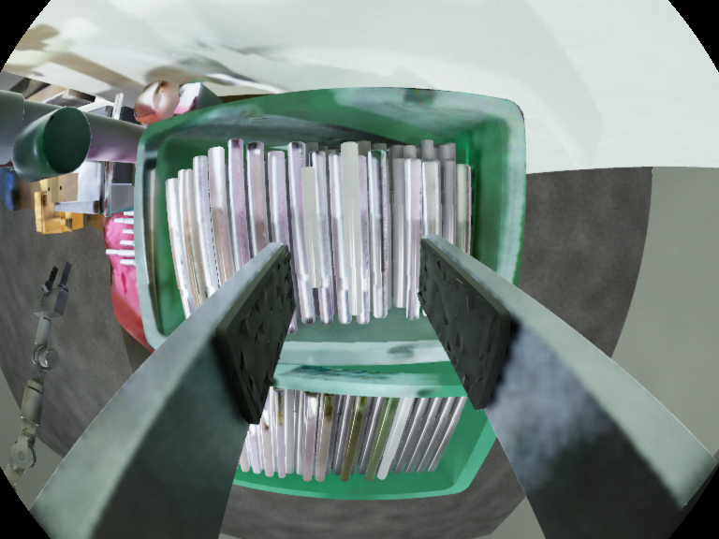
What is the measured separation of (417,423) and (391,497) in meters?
0.108

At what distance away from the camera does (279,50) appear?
178mm

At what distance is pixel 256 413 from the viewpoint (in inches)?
1.81

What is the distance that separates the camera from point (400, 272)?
0.739ft

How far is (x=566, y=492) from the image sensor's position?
0.79 inches

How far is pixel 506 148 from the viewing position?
17.0 centimetres

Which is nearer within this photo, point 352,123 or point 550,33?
point 550,33

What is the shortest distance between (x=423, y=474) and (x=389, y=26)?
0.440 meters

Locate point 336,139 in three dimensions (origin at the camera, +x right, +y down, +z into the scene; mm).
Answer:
(-21, -120, 242)

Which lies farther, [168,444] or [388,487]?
[388,487]

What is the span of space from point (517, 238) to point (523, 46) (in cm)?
13.9

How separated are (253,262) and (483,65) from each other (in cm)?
22.0

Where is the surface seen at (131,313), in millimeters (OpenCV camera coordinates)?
(-347, 66, 328)

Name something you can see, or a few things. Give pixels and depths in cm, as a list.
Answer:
- rod [380, 267]: 20.8 cm

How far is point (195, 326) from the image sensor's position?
3.8 cm

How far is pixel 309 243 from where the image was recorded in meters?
0.189

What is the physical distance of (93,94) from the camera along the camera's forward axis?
0.614 feet

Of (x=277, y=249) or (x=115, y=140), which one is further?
(x=115, y=140)
